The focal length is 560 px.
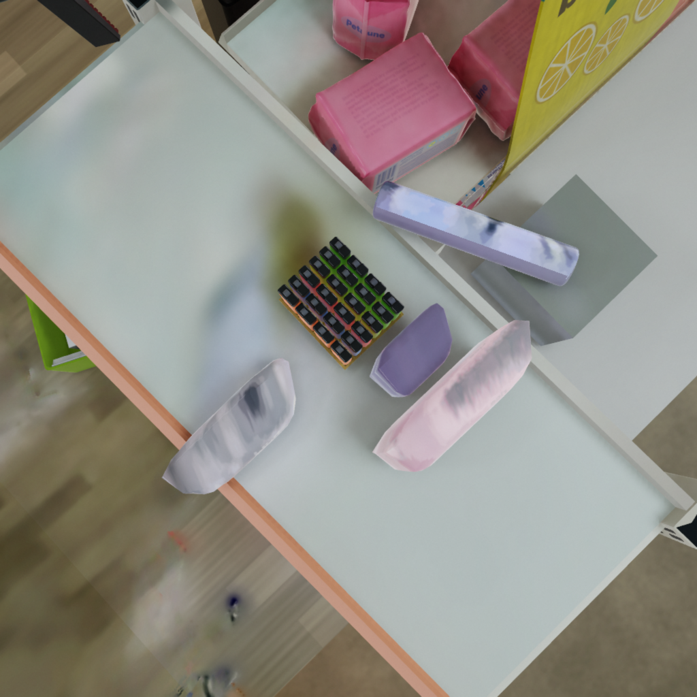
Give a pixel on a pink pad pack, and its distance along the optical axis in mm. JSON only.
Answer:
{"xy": [371, 103], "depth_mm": 542}

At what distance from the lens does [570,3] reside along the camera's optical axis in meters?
0.422

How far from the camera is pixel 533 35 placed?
0.421m

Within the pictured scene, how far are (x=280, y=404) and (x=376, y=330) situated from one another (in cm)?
11.2

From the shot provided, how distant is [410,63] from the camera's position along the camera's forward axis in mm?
547

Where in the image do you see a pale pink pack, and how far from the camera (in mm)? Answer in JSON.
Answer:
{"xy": [414, 450], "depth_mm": 461}

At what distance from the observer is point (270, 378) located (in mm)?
509

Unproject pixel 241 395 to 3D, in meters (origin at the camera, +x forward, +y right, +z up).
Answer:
(0.501, -0.096, -0.042)

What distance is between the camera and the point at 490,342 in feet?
1.533

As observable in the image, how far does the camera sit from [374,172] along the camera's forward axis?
54.5 cm

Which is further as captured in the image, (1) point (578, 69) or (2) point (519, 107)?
(1) point (578, 69)

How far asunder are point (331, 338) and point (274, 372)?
2.54 inches

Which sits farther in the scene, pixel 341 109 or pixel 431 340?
pixel 341 109

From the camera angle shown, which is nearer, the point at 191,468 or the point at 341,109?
the point at 191,468

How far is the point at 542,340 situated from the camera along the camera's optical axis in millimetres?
591

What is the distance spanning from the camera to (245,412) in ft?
1.639

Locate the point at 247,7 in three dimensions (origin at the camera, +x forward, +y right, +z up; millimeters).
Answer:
(1241, -225, 759)

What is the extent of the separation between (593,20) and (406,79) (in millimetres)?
169

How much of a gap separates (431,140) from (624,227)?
0.669 feet
